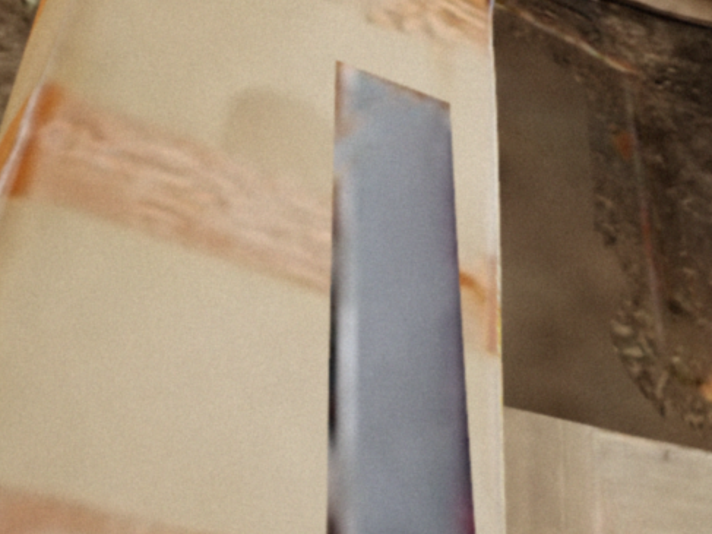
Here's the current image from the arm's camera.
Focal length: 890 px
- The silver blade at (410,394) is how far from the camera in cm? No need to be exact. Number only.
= 12
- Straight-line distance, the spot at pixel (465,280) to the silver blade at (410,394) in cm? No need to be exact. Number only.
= 21
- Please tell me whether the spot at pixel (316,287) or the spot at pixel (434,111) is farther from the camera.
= spot at pixel (316,287)
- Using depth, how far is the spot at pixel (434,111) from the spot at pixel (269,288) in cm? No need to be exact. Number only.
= 16
